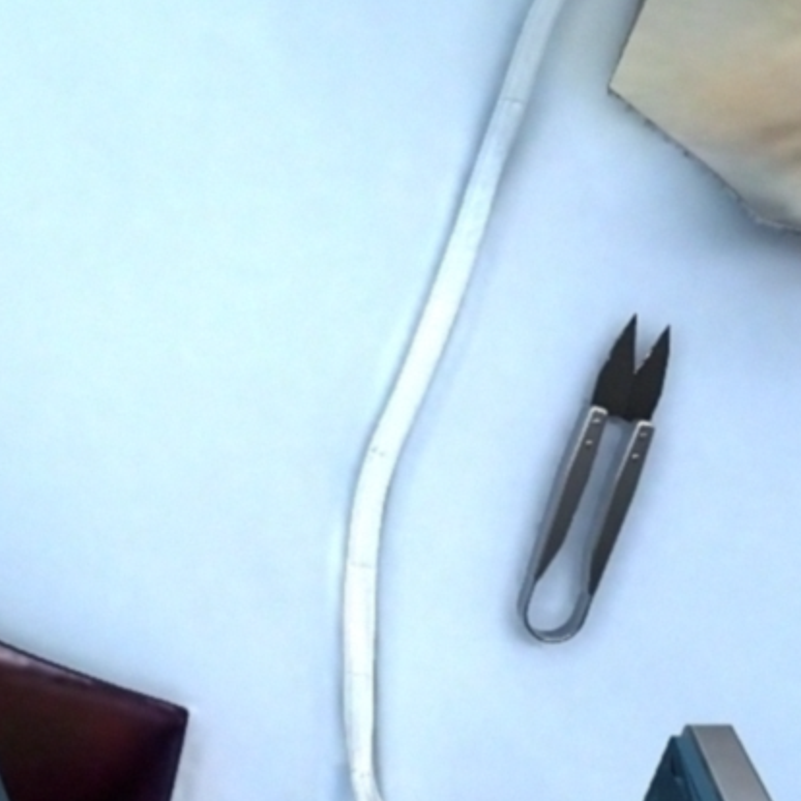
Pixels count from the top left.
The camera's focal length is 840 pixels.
Input: From this photo, how wide is the small thread clippers?
Output: The small thread clippers are approximately 2.5 cm in width.
Input: how long the small thread clippers in real life
Output: Judging from the image, the small thread clippers are about 9.3 cm long.
Input: What's the distance from my viewpoint to the white cord?
Output: Looking through the camera, the white cord is about 27.0 cm away.
Input: How far into the scene is the small thread clippers, counting from the camera?
Output: The distance from the camera to the small thread clippers comes out to 25.7 cm.
